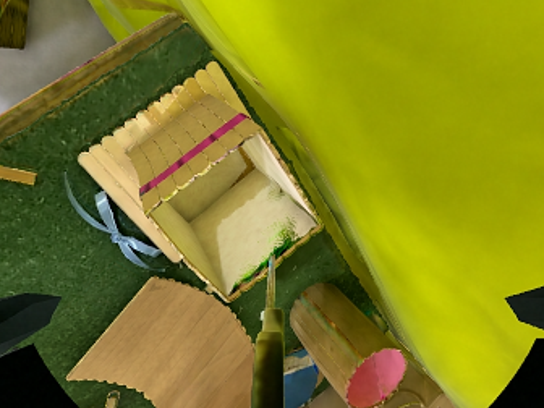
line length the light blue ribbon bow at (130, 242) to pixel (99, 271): 37 mm
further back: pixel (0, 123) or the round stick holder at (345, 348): the round stick holder at (345, 348)
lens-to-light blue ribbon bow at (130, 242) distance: 317 mm
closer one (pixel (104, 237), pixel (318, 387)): pixel (104, 237)
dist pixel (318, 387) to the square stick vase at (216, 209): 279 mm
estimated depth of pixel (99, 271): 323 mm
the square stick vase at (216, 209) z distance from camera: 321 mm
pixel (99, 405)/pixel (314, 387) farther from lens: pixel (314, 387)
